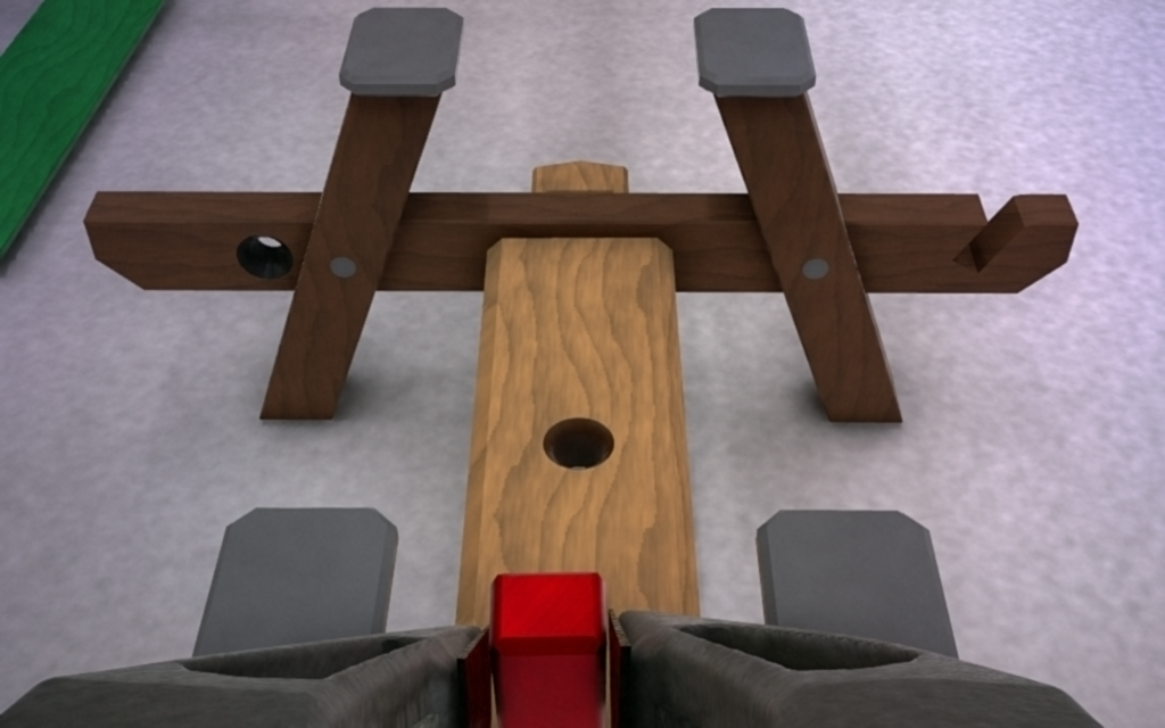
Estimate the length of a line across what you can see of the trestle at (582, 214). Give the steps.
Actual span ~ 19.1 cm
Opposite edges: (87, 211), (1076, 217)
Apparent span = sqrt((1076 - 87)**2 + (217 - 211)**2) = 989 px
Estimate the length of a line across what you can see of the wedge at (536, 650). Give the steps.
Actual span ~ 1.2 cm
Opposite edges: (489, 650), (607, 650)
Apparent span = 607 - 489 = 118 px
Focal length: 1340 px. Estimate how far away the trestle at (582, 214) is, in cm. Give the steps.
Distance = focal length * actual span / apparent span = 1340 * 19.1 / 989 = 25.9 cm
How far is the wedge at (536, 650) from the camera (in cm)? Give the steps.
Distance = focal length * actual span / apparent span = 1340 * 1.2 / 118 = 13.6 cm
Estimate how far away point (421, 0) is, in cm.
43.2
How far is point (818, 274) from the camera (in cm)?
26.2
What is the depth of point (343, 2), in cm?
43.1
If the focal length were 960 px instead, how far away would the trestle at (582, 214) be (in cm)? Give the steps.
Distance = focal length * actual span / apparent span = 960 * 19.1 / 989 = 18.5 cm
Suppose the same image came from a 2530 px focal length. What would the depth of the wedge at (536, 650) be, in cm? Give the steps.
Distance = focal length * actual span / apparent span = 2530 * 1.2 / 118 = 25.7 cm
